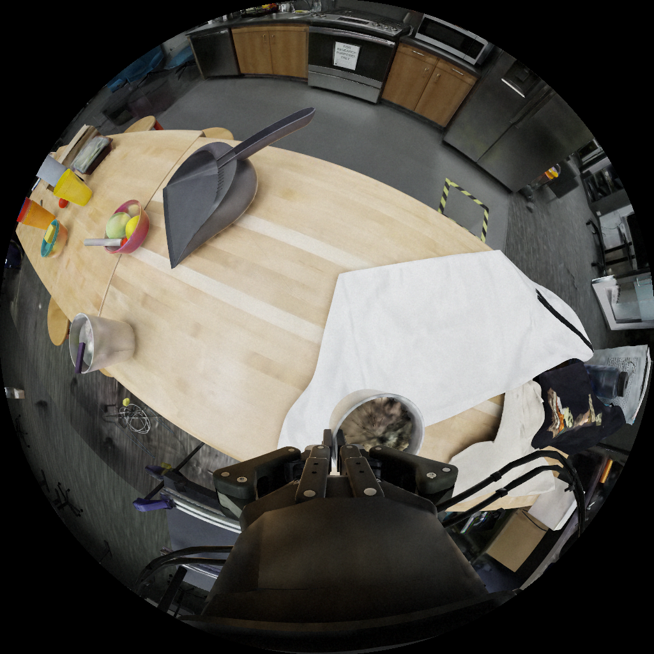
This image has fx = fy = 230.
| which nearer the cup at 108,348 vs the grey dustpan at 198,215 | the cup |
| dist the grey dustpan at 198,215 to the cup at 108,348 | 29.1 cm |
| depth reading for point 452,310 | 36.7 cm |
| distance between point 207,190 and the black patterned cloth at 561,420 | 89.6 cm |
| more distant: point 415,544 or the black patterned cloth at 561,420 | the black patterned cloth at 561,420 |
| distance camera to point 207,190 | 35.0 cm |
